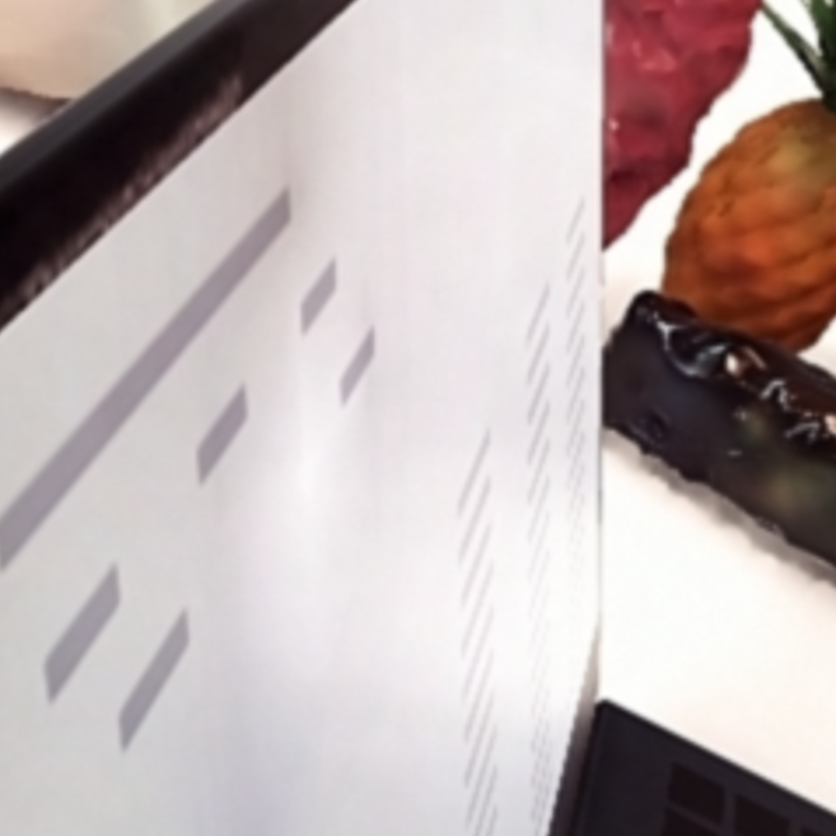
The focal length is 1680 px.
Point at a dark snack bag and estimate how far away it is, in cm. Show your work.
Pixel: (802, 428)
Endpoints: (727, 502), (807, 362)
Span in pixels = sqrt((807 - 727)^2 + (502 - 362)^2) = 161 px
Actual span ≈ 5.7 cm
Depth = focal length * actual span / span in pixels = 1680 * 5.7 / 161 = 59.5 cm
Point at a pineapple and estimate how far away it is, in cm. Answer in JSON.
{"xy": [753, 250], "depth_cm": 62.9}
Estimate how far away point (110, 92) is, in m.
0.125
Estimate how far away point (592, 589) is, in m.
0.427
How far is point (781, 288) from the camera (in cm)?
63.1
